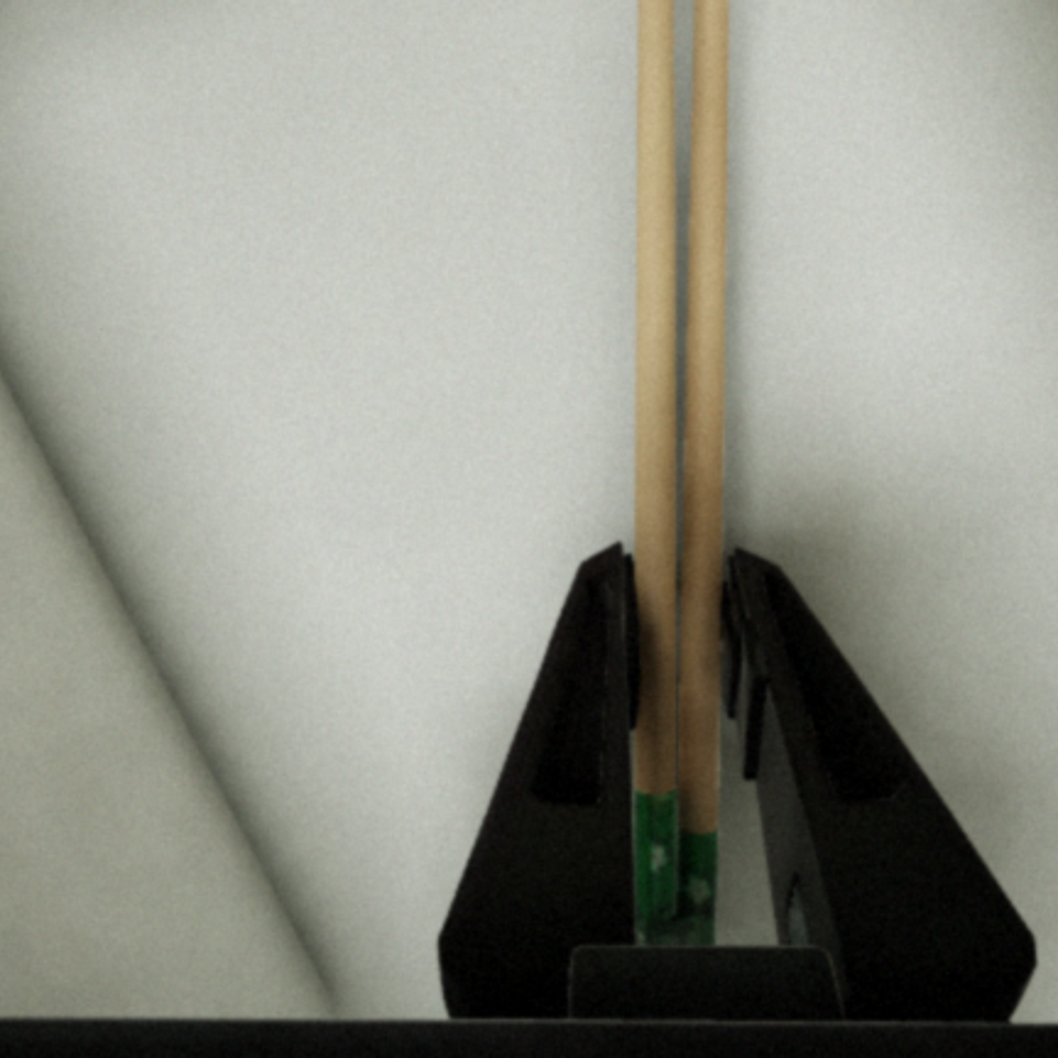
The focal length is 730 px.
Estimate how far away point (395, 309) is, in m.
0.144
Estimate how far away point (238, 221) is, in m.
0.143
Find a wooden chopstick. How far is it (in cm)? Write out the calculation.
Location: (674, 895)
Edge pixels: (634, 472), (724, 472)
Apparent size = 724 - 634 = 90 px
Physical size ~ 1.4 cm
Distance from the camera = focal length * physical size / apparent size = 730 * 1.4 / 90 = 11.4 cm
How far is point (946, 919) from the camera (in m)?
0.063
